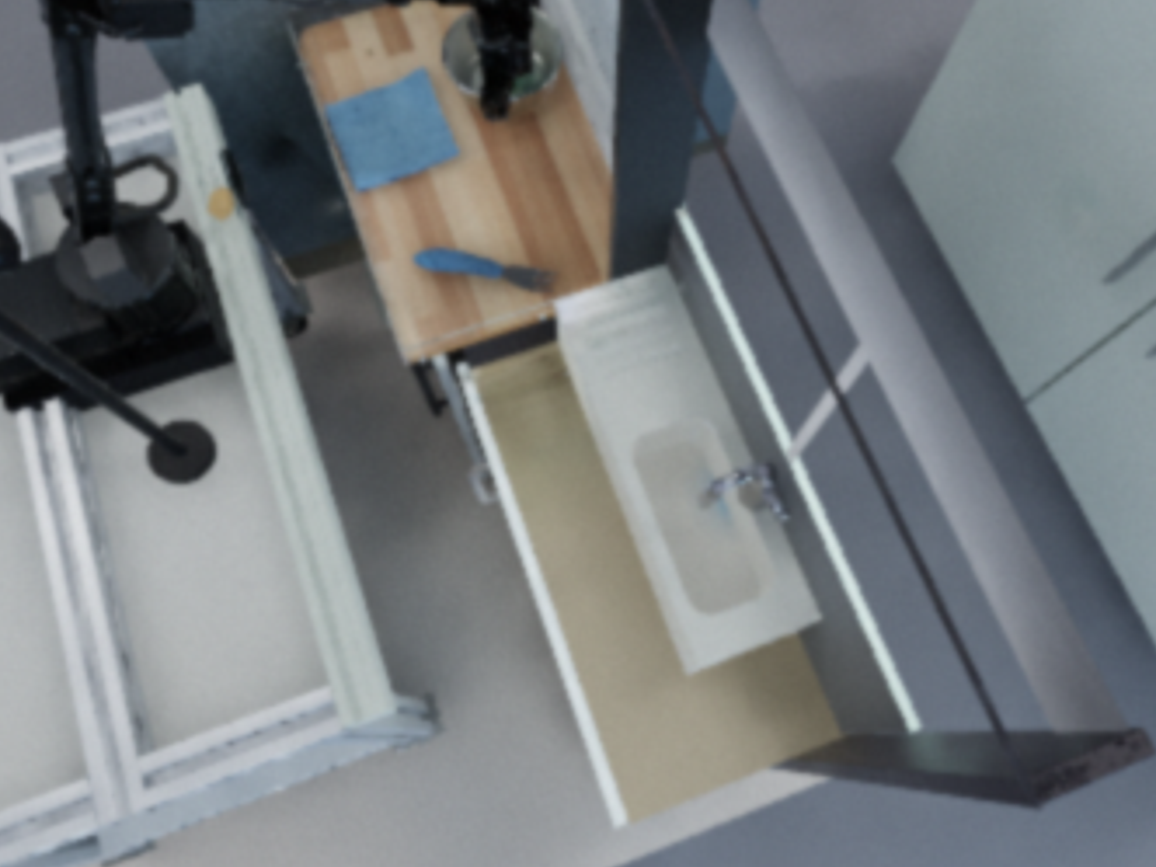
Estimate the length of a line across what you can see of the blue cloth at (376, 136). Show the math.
True size: about 10.8 cm
Opposite edges: (341, 151), (441, 111)
Size in pixels = sqrt((441 - 341)^2 + (151 - 111)^2) = 108 px
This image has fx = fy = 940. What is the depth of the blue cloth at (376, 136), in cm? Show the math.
Distance = focal length * true size / size in pixels = 940 * 10.8 / 108 = 94.0 cm
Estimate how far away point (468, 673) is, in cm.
129.2
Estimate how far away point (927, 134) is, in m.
1.397
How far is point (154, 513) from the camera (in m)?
0.867
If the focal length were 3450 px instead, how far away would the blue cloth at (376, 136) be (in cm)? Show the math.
Distance = focal length * true size / size in pixels = 3450 * 10.8 / 108 = 345.0 cm
